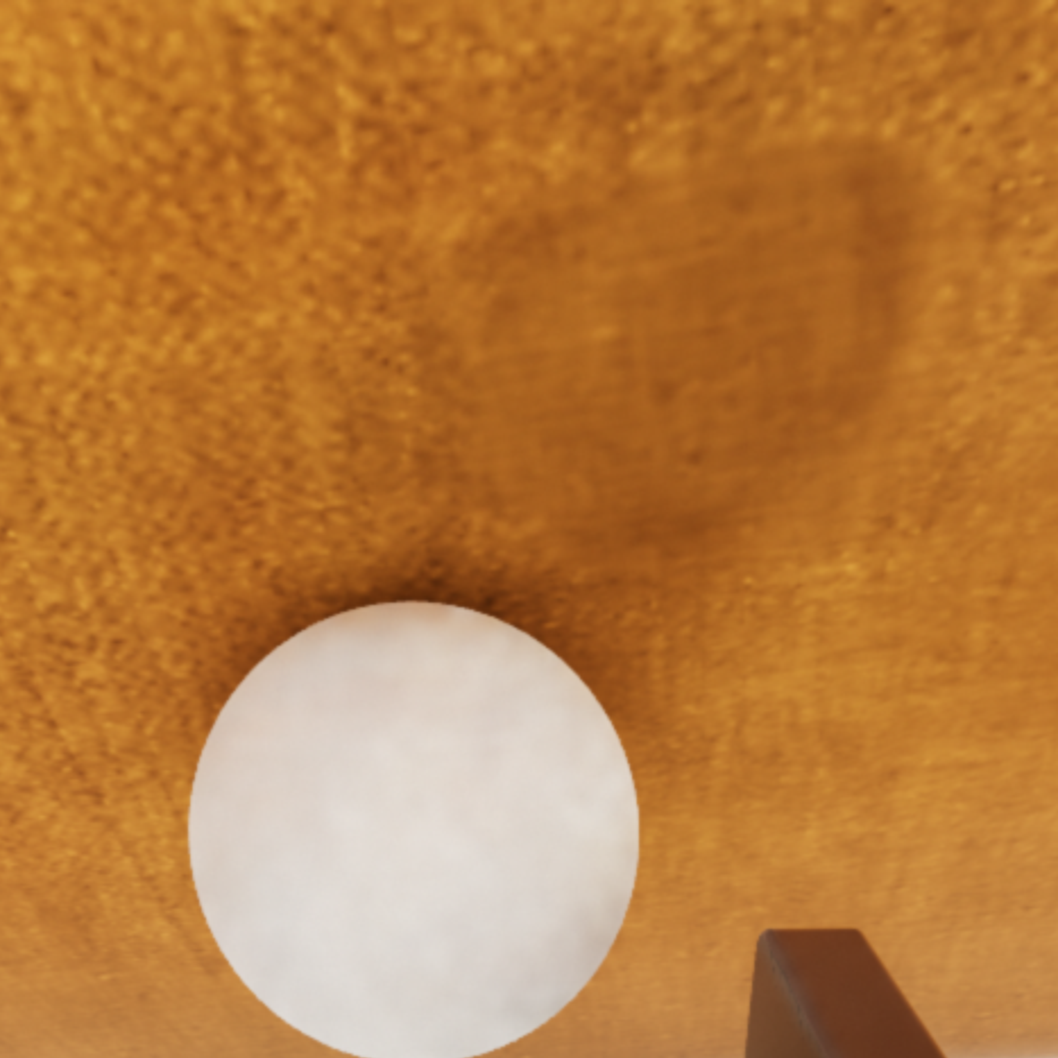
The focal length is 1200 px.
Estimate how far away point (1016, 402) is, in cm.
9.6
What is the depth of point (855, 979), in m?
0.08
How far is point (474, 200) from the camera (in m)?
0.09
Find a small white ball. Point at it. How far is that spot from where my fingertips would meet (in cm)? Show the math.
Where the fingertips would meet: at (361, 1013), depth ≈ 9.5 cm
Small white ball: at (368, 816), depth ≈ 8.4 cm
Forward = object depth − fingertip depth = 8.4 − 9.5 = -1.1 cm
Right of the fingertips ≈ 0.0 cm
Down from the fingertips ≈ -1.8 cm
Straight-line distance = √(forward² + right² + down²) = √((-1.1)² + 0.0² + (-1.8)²) = 2.1 cm
